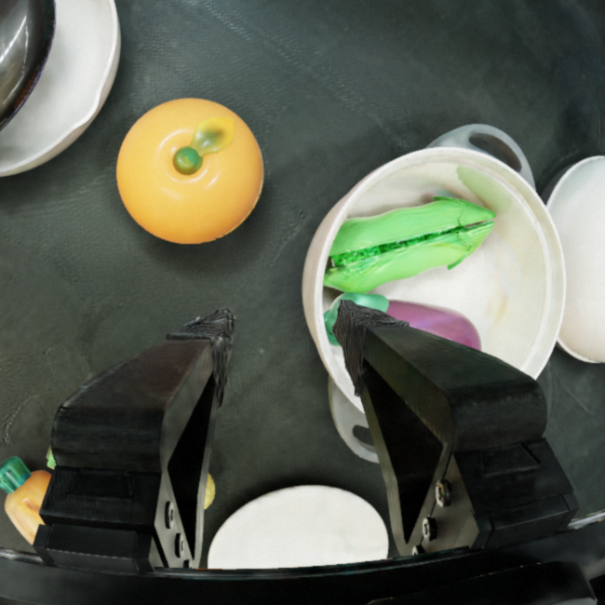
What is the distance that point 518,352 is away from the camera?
206 millimetres

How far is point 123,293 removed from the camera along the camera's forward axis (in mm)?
209

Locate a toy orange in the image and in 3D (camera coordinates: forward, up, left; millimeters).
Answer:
(208,188), at (161, 40, 33)

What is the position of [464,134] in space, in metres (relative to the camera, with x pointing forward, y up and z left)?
(0.181, 0.069, -0.069)

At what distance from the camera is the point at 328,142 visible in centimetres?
21.9

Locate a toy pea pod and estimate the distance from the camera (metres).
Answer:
[380,224], 0.205 metres

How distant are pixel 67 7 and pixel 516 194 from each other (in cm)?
23.0

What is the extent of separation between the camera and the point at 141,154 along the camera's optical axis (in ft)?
0.514

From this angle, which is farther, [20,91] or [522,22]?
[522,22]

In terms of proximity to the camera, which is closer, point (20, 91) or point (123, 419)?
point (123, 419)

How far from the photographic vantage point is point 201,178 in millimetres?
160

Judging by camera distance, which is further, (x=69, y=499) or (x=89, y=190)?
(x=89, y=190)

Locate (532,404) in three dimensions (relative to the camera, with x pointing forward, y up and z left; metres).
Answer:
(0.076, -0.018, -0.041)

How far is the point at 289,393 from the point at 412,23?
205mm

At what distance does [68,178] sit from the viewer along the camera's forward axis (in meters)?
0.197

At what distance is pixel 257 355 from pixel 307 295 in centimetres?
4.6

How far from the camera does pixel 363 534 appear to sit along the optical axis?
242mm

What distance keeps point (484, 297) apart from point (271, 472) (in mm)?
143

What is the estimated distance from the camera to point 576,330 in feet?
0.738
